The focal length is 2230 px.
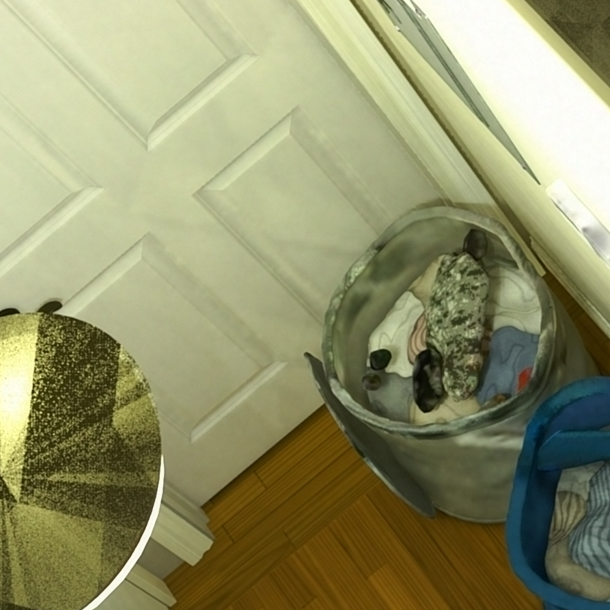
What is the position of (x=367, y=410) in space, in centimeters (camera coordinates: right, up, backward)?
(11.4, -19.2, -404.5)

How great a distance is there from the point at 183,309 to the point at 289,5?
2.264 ft

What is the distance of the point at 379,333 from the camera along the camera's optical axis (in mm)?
4260

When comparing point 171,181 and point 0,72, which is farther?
point 171,181

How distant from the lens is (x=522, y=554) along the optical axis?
3.814m

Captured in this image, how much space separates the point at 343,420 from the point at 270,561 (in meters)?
0.523

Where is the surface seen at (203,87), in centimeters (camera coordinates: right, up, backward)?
(-17.1, 36.7, -376.2)

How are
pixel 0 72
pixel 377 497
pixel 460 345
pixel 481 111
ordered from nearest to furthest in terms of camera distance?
1. pixel 481 111
2. pixel 0 72
3. pixel 460 345
4. pixel 377 497

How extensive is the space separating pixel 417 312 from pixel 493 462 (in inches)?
13.23

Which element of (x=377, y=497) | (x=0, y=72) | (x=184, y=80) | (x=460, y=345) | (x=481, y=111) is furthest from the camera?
(x=377, y=497)

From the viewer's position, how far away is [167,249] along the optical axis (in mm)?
3996

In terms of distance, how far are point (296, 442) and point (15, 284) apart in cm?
97.9

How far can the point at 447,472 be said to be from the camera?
4.198m

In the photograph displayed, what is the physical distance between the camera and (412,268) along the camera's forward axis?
4.304 metres

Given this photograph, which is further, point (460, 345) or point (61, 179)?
point (460, 345)

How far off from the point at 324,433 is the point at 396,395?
43.2cm

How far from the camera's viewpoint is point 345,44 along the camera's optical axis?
3.717 m

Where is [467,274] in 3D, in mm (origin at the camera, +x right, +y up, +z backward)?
(299, 55, -4093)

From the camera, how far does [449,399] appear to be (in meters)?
4.141

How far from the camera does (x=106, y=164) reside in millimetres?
3747

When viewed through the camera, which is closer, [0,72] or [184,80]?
[0,72]

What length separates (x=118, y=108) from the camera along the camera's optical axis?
12.077 ft

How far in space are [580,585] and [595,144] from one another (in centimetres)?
182.8
